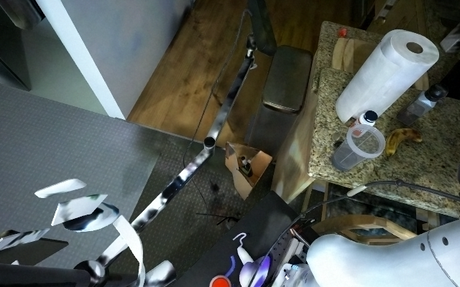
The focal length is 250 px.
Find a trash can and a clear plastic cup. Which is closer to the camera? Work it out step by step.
Trash can: at (278, 94), depth: about 132.9 cm
Clear plastic cup: at (361, 145), depth: about 78.5 cm
Depths: 78.5 < 132.9
Closer: clear plastic cup
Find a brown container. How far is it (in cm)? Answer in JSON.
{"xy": [244, 187], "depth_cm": 156.0}
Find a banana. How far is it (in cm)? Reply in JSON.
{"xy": [403, 133], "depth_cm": 87.3}
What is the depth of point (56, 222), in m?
0.433
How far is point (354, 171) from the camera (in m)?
0.829
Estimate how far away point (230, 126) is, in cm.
201.3
